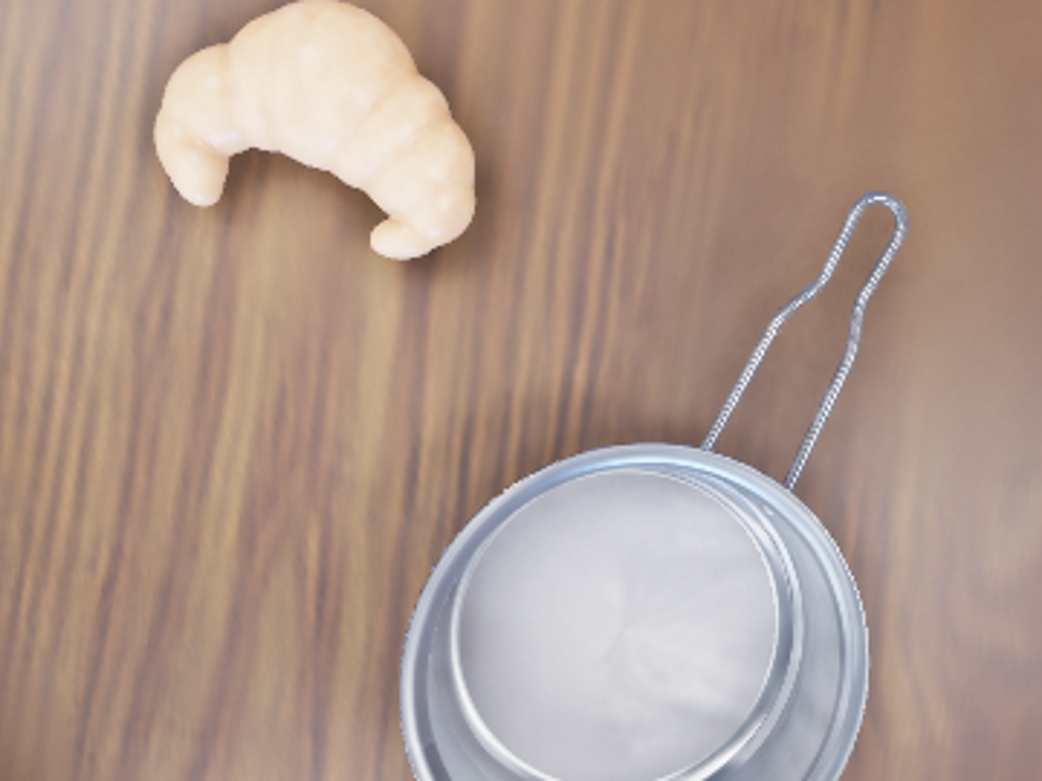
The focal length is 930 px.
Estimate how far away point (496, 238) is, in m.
0.215
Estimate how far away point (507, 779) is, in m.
0.219
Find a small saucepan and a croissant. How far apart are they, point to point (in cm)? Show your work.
Small saucepan: pixel (681, 666), depth ≈ 22.7 cm
Croissant: pixel (328, 62), depth ≈ 18.1 cm
Gap in the image plane ≈ 15.1 cm
Depth gap = 22.7 − 18.1 = 4.6 cm
Total distance = √(gap in the image plane² + depth gap²) = √(15.1² + 4.6²) = 15.8 cm
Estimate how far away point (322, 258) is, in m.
0.209
